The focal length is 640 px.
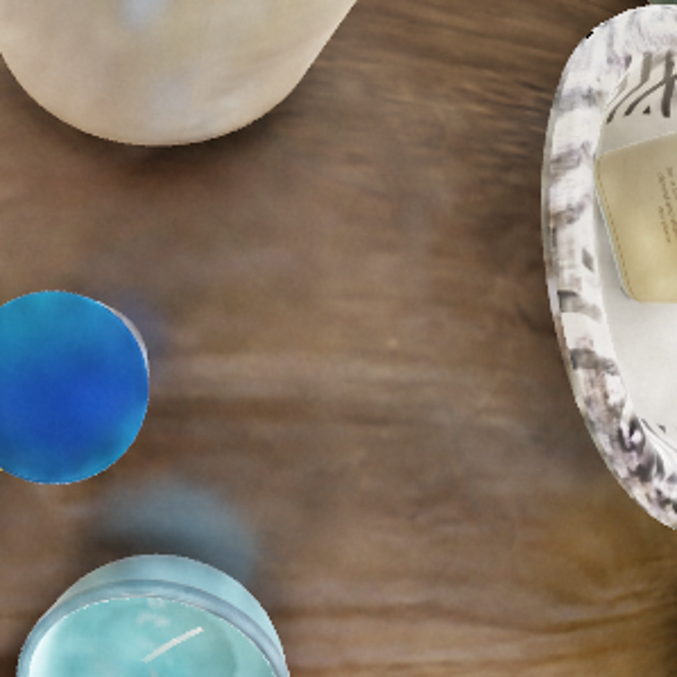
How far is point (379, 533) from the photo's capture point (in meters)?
0.167

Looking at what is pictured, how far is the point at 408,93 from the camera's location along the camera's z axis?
0.166 meters

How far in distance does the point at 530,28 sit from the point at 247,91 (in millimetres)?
109

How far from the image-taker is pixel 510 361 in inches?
6.95

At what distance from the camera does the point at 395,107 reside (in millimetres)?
165

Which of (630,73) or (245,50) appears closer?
(245,50)

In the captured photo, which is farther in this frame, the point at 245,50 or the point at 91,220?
the point at 91,220

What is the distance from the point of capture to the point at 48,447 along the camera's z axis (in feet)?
0.282

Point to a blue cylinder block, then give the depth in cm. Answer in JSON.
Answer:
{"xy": [57, 372], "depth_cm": 8.6}

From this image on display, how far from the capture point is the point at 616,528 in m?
0.192

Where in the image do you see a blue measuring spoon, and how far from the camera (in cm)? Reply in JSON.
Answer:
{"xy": [159, 630], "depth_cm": 14.7}

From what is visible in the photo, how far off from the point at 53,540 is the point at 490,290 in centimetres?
13.2

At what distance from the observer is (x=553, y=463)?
183 millimetres

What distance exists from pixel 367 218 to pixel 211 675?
0.124 metres

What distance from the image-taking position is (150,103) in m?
0.110

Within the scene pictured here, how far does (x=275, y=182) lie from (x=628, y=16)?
105 mm

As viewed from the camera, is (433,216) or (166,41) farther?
(433,216)

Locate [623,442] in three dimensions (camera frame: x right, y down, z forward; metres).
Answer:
(0.067, 0.021, 0.140)

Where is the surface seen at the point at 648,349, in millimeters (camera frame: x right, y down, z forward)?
(97, 0, 187)
